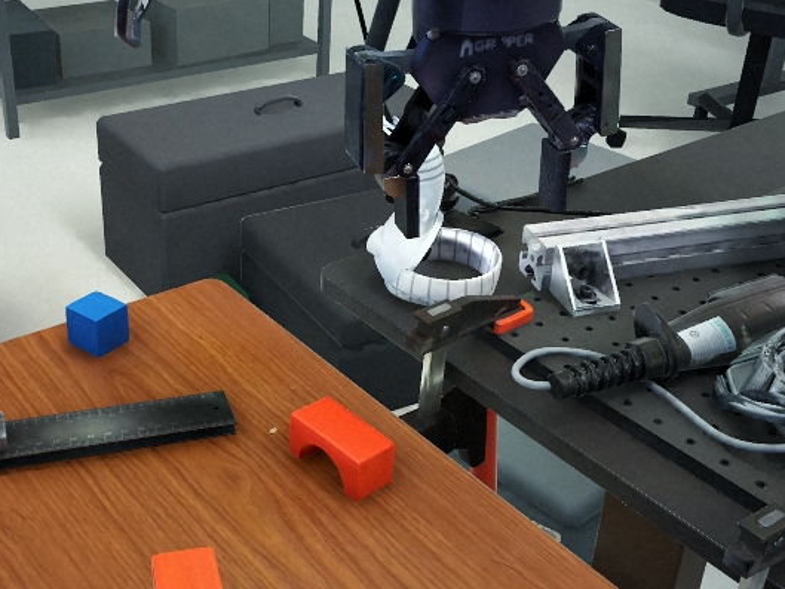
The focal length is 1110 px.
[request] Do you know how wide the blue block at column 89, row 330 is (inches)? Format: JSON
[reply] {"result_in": 1.6}
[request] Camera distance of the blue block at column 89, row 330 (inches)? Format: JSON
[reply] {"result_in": 29.0}
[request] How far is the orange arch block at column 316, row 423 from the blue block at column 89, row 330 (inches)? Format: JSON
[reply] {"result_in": 7.3}
